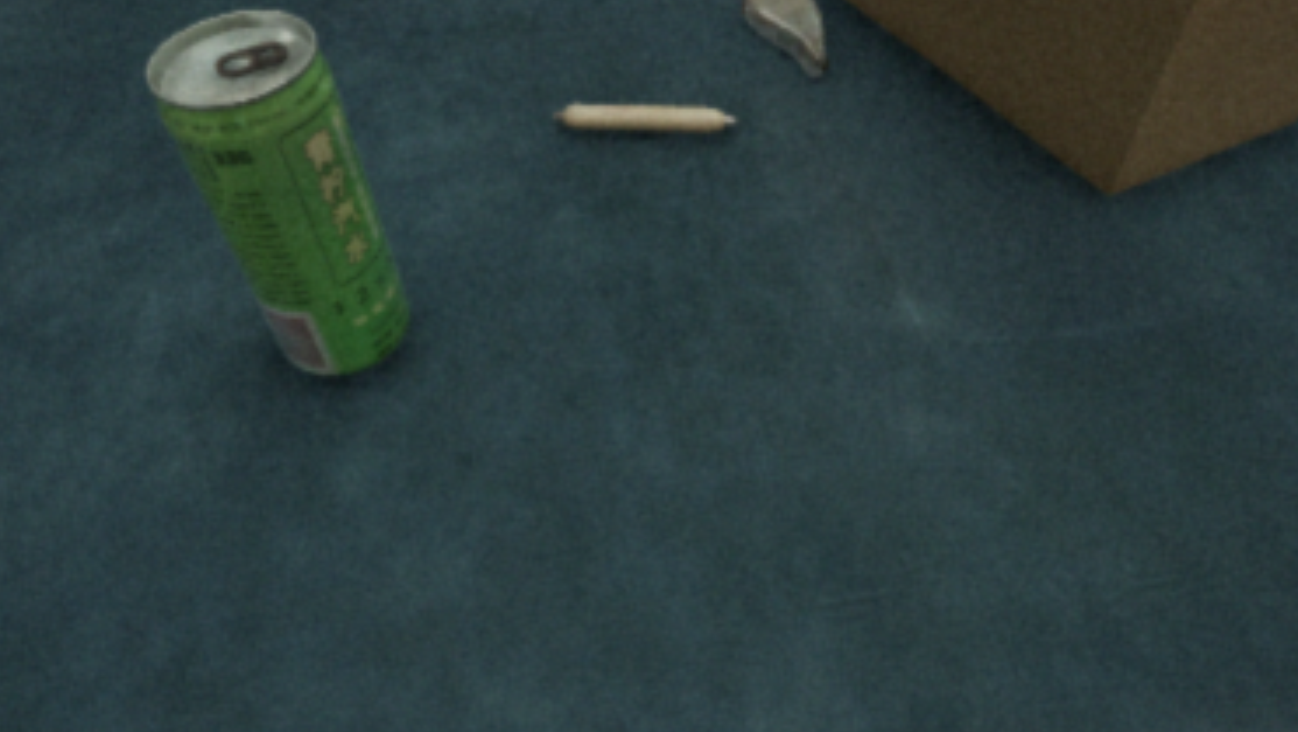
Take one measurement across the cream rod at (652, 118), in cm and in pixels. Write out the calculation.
True size ≈ 9.9 cm
Edge pixels: (553, 115), (738, 121)
Size in the image = sqrt((738 - 553)^2 + (121 - 115)^2) = 185 px
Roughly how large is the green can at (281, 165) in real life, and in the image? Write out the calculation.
True size ≈ 14.8 cm
Edge pixels: (208, 18), (380, 363)
Size in the image = sqrt((380 - 208)^2 + (363 - 18)^2) = 385 px
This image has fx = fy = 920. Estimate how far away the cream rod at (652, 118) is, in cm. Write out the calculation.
Distance from the camera = focal length * true size / size in the image = 920 * 9.9 / 185 = 49.2 cm
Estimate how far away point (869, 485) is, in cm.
35.0
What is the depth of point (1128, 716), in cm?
29.2
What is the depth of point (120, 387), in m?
0.40
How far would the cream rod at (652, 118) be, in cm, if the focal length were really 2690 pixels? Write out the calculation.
Distance from the camera = focal length * true size / size in the image = 2690 * 9.9 / 185 = 144.0 cm
